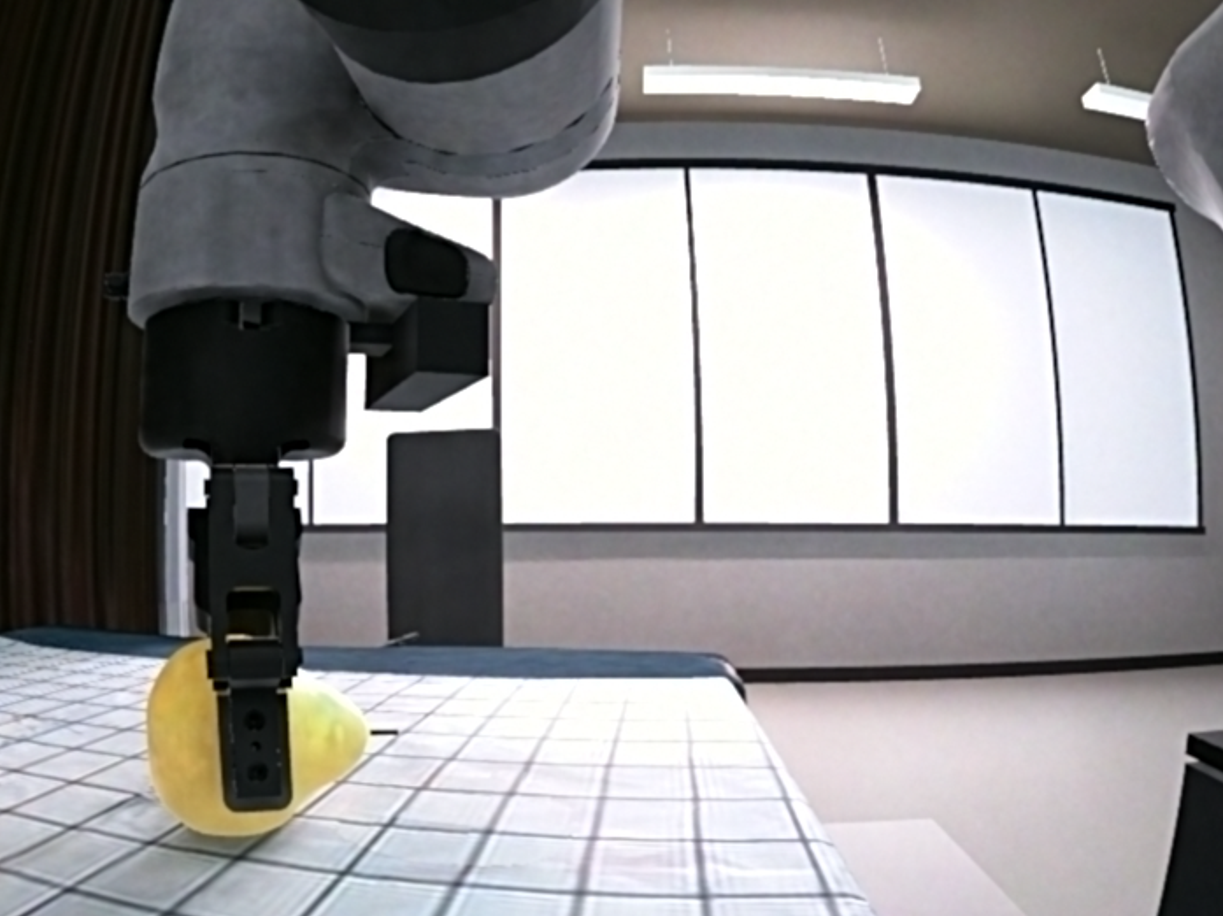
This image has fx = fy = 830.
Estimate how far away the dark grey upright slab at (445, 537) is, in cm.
154.6
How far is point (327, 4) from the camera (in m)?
0.17
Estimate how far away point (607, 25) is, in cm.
21.4
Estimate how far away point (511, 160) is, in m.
0.26
